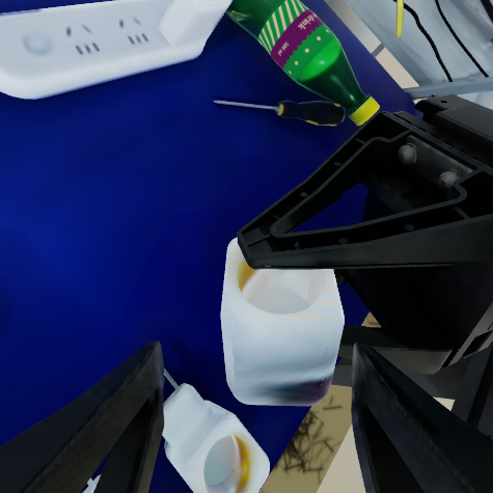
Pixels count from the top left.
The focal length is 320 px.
Q1. In the direction the gripper is pointing, how far off is the white plug adapter near <243, 470>?
A1. Approx. 1.7in.

Q2. by how far is the white power strip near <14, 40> above or below the gripper axis in the wrist cam image
A2. 4.2in up.

Q3. What distance is the green plastic bottle near <326, 78> from the robot's fingertips?
A3. Approx. 12.2in.

Q4. what's the in-plane offset to the white plug adapter near <243, 470> from the tool tip's line
A4. 0.2in to the left, 4.5in down.

Q5. Starting from the current fingertip position, how should the arm move in the gripper frame to reach the white charger plug near <187, 26>?
A5. 2.2in to the left, 4.9in up, 8.4in forward.

Q6. Should the end effector go left or right so it's aligned with point <478, 367>?
A6. Right.

